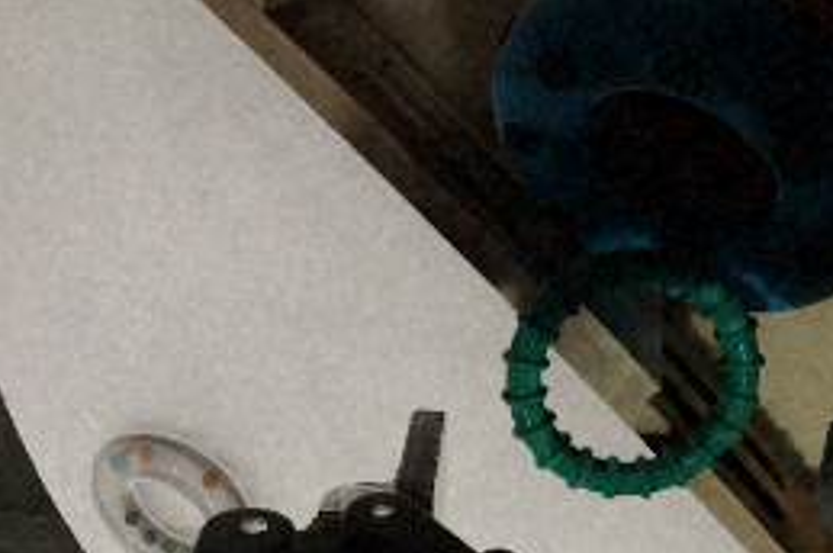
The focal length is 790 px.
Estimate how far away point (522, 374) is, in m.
0.178
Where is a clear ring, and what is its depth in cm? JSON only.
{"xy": [146, 551], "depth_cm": 33.1}
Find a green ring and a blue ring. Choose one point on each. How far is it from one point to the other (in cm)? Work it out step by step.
Green ring: pixel (532, 345), depth: about 17.6 cm
Blue ring: pixel (783, 101), depth: about 12.5 cm
Offset across the image: about 5.8 cm
Depth offset = 17.6 - 12.5 = 5.1 cm
Distance = sqrt(offset across the image^2 + depth offset^2) = sqrt(5.8^2 + 5.1^2) = 7.7 cm
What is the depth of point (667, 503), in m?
0.273
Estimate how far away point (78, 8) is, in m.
0.228
